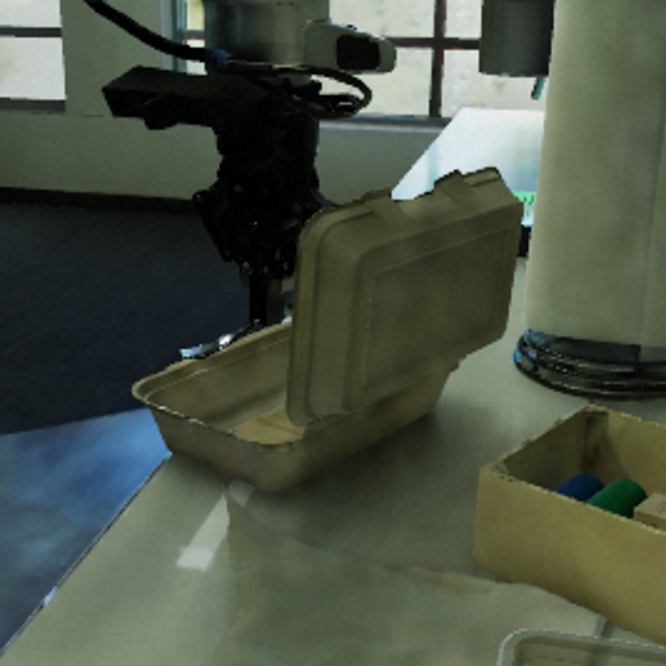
Relative to the camera, the beige takeout container located at (360, 295) sits at a depth of 24.3 inches.
The straight-line distance between the white paper towel roll located at (629, 113) and the beige takeout container located at (360, 295) is 12.1 inches.
In this image, the depth of the white paper towel roll located at (629, 113) is roughly 31.4 inches.
The point at (420, 320) is at a depth of 27.0 inches.
